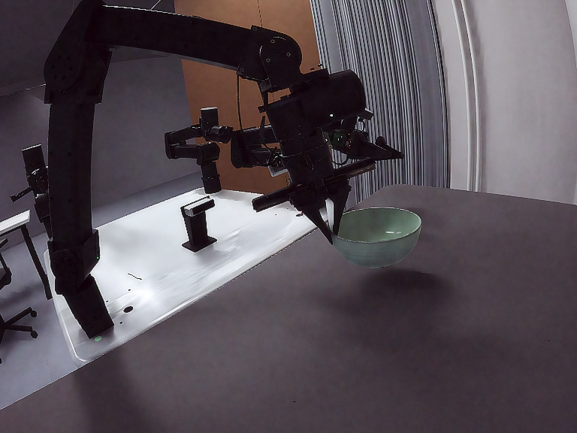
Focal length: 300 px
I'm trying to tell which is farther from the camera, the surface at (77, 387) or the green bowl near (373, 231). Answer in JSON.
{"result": "green bowl near (373, 231)"}

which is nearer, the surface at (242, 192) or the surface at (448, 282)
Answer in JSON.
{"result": "surface at (448, 282)"}

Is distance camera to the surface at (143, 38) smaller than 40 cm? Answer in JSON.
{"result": true}

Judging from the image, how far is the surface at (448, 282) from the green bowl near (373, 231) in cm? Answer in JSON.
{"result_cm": 14.6}

